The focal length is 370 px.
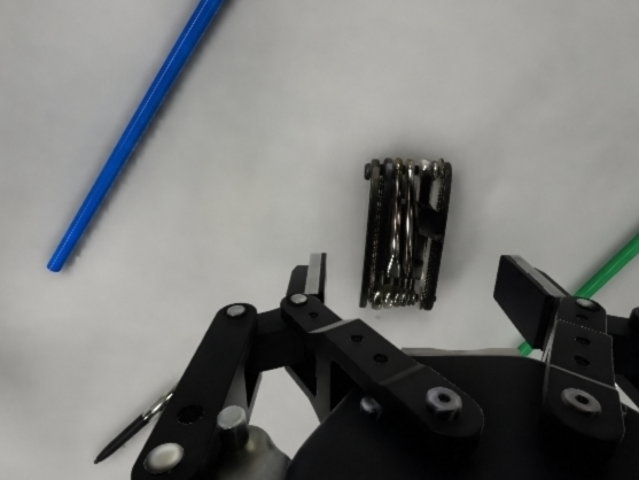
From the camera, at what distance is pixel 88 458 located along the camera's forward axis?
316 mm

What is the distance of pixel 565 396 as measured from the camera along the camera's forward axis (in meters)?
0.066

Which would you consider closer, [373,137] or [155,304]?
[373,137]

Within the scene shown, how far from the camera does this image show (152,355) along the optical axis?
0.272 m

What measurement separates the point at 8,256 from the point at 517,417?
0.302 meters

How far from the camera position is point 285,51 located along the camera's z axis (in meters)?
0.196

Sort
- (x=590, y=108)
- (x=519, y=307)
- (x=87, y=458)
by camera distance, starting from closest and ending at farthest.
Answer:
(x=519, y=307)
(x=590, y=108)
(x=87, y=458)

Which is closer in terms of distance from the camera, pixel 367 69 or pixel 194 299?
pixel 367 69

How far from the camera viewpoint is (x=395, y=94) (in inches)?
7.85

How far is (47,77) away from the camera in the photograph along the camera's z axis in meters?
0.208

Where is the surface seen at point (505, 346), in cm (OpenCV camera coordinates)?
(13.3, 7.6, 25.3)

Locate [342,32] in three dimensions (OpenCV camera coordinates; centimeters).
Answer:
(1.2, -10.5, 19.1)

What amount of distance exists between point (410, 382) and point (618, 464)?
3.9 cm

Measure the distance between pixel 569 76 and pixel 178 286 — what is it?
26.1 centimetres

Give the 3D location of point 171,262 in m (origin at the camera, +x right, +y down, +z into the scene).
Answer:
(-0.096, 0.015, 0.243)

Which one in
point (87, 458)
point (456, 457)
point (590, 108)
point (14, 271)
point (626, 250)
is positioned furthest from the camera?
point (87, 458)

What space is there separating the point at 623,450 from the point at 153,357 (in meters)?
0.279

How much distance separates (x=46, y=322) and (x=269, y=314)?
233mm

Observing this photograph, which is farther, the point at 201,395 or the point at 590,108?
the point at 590,108

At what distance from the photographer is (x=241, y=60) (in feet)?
0.651

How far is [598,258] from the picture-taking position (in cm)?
22.5

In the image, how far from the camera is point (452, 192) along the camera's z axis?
216 mm

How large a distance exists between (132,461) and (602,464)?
1.189 feet
